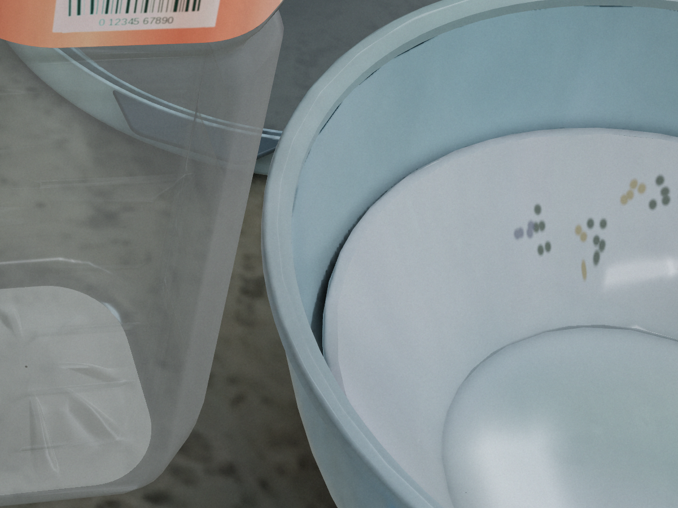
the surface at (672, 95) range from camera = 55.4 centimeters.
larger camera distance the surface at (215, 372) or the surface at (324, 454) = The surface at (215, 372).
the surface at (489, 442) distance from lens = 51.9 centimeters.
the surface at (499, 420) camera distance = 52.5 centimeters.
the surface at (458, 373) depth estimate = 53.1 centimeters.
